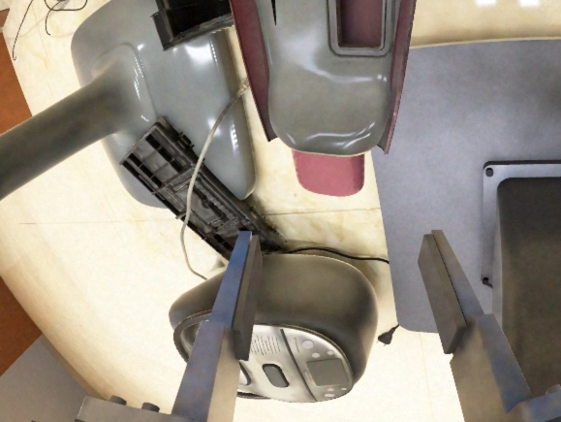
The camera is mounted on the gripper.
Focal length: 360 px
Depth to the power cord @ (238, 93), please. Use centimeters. 48.9
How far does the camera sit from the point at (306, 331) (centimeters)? 46.8
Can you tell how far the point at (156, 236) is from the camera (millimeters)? 873
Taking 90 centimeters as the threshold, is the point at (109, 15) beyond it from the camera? nope
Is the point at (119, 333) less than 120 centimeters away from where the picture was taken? nope
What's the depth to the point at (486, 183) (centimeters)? 38.1
